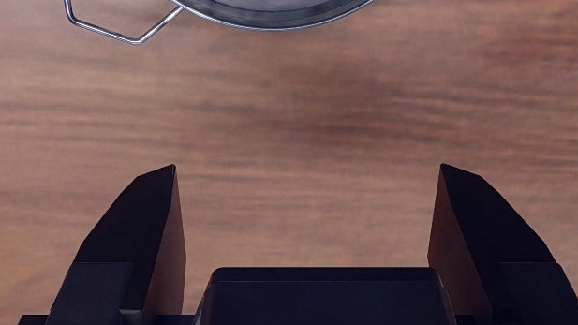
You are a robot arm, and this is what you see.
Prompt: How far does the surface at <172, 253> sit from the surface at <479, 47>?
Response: 143 mm

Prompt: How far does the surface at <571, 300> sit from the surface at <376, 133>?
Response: 138 mm

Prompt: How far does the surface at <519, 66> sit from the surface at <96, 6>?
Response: 141 mm

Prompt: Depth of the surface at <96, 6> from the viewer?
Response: 213 mm

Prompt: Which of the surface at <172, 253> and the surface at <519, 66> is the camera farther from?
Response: the surface at <519, 66>

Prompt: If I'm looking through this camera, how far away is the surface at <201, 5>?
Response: 191 mm

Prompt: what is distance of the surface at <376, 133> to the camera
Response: 241 mm

